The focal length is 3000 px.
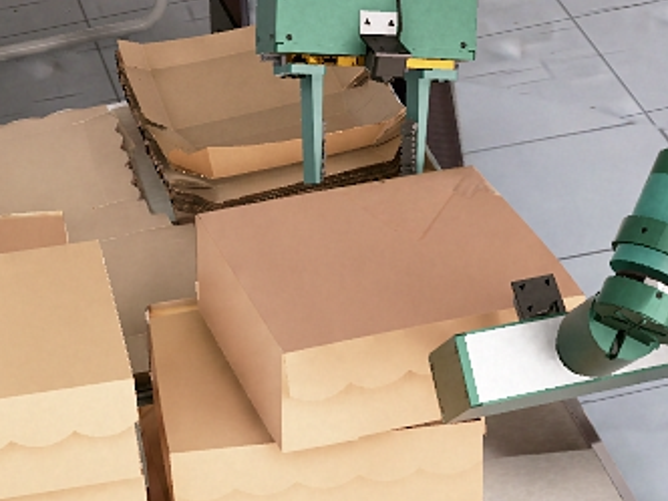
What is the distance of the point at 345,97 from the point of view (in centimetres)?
301.8

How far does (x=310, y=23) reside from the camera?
207.6 cm

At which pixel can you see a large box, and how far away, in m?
(5, 405), 1.864 m

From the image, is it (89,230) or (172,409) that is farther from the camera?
(89,230)

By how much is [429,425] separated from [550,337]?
0.706 feet

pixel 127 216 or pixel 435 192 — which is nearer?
pixel 435 192

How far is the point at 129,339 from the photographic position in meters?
2.632

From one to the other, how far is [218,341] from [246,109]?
1004 millimetres

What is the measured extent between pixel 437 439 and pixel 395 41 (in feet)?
0.981

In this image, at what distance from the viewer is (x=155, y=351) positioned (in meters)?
2.048

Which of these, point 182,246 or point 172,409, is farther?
point 182,246

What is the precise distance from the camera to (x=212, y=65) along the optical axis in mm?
3083

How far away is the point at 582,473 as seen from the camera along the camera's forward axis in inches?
94.93

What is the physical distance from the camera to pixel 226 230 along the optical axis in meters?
2.029

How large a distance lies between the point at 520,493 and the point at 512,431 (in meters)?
0.092

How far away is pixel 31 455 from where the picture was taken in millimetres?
1886

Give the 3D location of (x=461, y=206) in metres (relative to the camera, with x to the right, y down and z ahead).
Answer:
(0.087, -0.030, 2.046)

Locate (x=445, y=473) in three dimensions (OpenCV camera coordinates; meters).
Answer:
(0.073, 0.146, 1.964)
